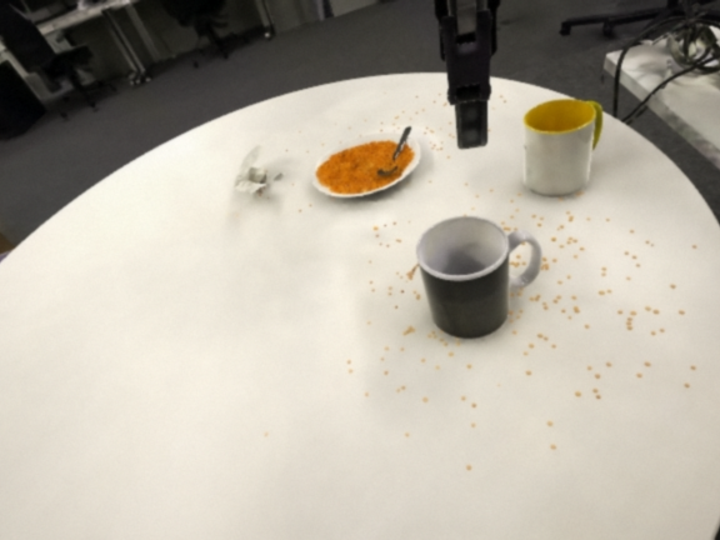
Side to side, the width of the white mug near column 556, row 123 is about 85 millimetres.
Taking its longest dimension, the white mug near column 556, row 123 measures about 125 millimetres.
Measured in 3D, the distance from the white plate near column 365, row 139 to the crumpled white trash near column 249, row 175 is 225 millimetres.
